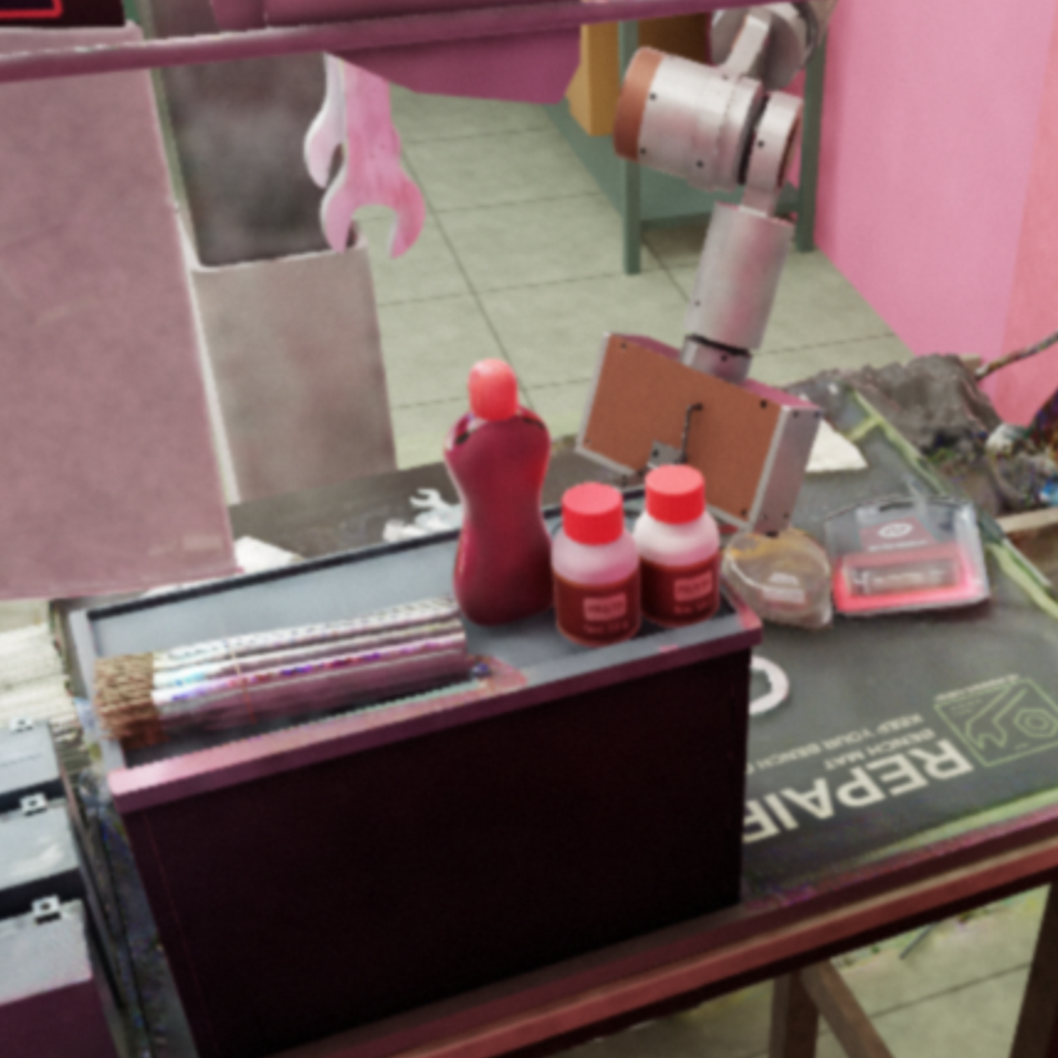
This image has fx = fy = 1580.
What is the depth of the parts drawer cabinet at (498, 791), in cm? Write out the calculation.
True span ≈ 29.5 cm
Edge pixels: (148, 905), (748, 711)
Span in pixels = √((748 - 148)² + (905 - 711)²) = 631 px
Distance from the camera = focal length × true span / span in pixels = 1580 × 29.5 / 631 = 73.9 cm
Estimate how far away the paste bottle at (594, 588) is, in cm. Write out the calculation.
True span ≈ 3.9 cm
Edge pixels: (554, 588), (639, 588)
Span in pixels = 639 - 554 = 85 px
Distance from the camera = focal length × true span / span in pixels = 1580 × 3.9 / 85 = 72.5 cm
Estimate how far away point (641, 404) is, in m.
1.03
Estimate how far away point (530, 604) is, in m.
0.74
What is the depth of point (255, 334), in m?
1.28
